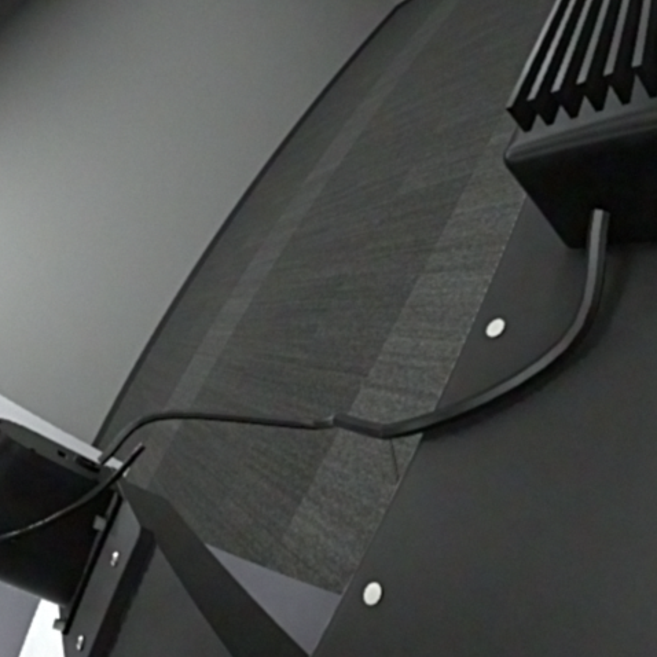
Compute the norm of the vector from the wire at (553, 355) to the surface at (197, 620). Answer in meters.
0.145

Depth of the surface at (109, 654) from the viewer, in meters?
0.191

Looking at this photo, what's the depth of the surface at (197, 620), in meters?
0.150

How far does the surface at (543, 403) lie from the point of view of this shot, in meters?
0.132

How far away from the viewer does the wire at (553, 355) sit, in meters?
0.131

